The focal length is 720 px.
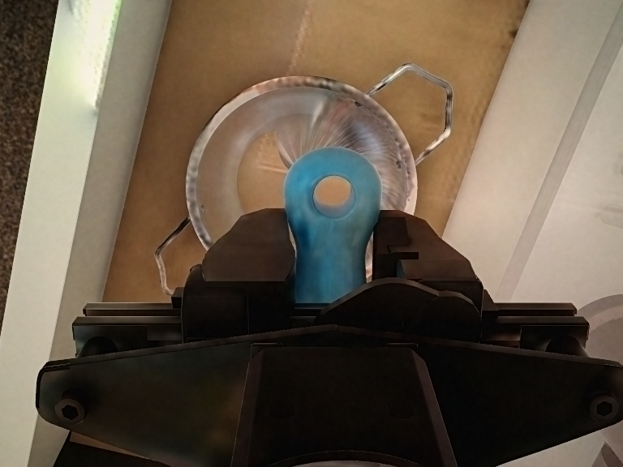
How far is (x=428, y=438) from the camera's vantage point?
9.1 cm

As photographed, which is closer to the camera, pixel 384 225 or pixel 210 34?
pixel 384 225

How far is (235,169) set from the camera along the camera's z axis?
0.327 meters

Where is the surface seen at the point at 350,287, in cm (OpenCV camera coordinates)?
(0.9, 1.3, 17.1)

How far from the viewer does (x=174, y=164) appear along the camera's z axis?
12.85 inches

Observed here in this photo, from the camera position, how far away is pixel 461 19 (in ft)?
1.025

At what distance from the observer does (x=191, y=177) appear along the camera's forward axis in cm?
30.1

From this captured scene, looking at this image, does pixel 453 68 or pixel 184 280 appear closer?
pixel 453 68

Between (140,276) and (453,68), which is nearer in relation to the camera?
(453,68)

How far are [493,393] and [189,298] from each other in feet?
0.184

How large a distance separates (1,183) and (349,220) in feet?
2.293

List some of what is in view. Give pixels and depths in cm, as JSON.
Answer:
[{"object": "silver metal bowl", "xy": [368, 131], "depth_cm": 31.7}]

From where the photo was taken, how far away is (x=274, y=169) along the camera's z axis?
329 millimetres

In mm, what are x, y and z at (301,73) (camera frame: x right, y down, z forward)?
(-5, -71, 318)

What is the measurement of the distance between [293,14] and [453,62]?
0.243ft

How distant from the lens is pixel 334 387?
10.3 cm

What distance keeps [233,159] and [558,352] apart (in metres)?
0.217

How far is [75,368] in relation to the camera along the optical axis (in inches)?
4.67
